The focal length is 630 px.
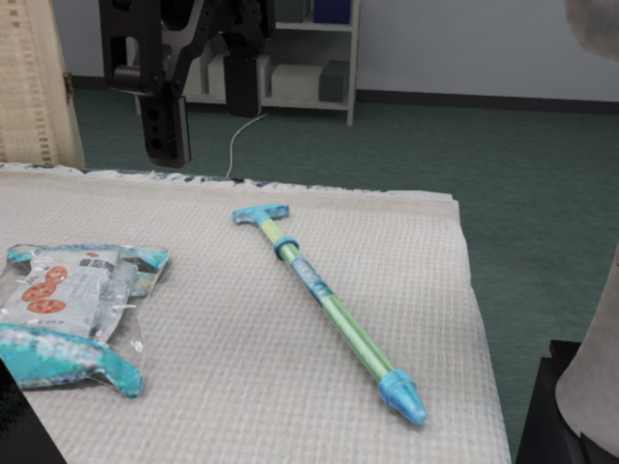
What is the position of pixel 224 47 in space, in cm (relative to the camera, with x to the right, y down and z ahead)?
(-5.3, -11.5, 39.2)

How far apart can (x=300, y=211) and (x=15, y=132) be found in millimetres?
494

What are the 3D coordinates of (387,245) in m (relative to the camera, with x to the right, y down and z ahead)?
(0.097, 0.016, 0.783)

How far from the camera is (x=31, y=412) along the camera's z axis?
0.420m

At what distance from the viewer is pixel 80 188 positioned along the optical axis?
91.5cm

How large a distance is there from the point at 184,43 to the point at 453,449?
365 mm

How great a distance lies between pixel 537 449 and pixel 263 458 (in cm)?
27.1

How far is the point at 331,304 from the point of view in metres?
0.622

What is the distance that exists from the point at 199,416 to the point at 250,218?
1.132ft

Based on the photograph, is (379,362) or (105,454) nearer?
(105,454)

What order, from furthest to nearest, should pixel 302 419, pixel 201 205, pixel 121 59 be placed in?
pixel 201 205
pixel 302 419
pixel 121 59

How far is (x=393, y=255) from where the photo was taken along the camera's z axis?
0.760 metres

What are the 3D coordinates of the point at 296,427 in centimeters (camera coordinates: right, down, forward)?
(-1.1, 15.8, 50.8)

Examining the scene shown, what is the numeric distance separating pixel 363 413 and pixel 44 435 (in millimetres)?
245

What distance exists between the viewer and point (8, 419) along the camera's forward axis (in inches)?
15.73

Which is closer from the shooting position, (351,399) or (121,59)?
(121,59)

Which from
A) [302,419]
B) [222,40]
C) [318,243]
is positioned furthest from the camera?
[318,243]

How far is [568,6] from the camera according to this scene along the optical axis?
0.408 meters

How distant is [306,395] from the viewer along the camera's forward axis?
0.541 metres

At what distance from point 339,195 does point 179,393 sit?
1.467 feet

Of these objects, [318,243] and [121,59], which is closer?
[121,59]

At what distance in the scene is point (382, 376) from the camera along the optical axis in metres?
0.533

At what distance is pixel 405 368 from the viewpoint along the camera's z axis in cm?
57.5
